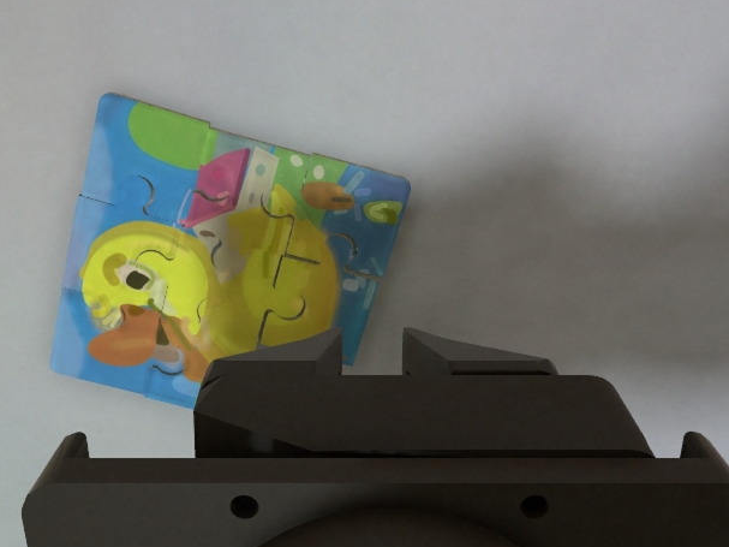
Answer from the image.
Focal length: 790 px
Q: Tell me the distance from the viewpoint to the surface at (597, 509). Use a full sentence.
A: The surface at (597, 509) appears at a camera distance of 0.109 metres.
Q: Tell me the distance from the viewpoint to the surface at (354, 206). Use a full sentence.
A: The surface at (354, 206) appears at a camera distance of 0.221 metres.
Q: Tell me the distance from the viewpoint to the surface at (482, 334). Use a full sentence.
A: The surface at (482, 334) appears at a camera distance of 0.240 metres.
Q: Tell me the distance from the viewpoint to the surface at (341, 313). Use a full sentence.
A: The surface at (341, 313) appears at a camera distance of 0.234 metres.
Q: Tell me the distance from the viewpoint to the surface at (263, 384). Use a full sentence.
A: The surface at (263, 384) appears at a camera distance of 0.130 metres.
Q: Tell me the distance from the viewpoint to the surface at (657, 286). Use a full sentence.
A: The surface at (657, 286) appears at a camera distance of 0.235 metres.
